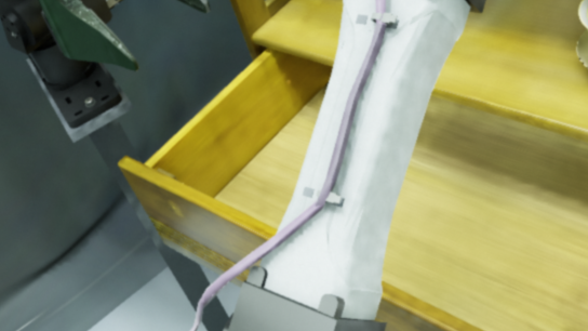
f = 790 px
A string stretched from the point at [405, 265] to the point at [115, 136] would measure 43.5 cm.
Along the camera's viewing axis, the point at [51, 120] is 152.0 cm out.
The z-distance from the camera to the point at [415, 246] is 81.3 cm.
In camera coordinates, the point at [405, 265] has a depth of 79.9 cm.
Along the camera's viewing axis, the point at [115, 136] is 102.5 cm out.
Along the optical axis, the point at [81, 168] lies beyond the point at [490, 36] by 79.5 cm.
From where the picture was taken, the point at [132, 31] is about 161.3 cm away.
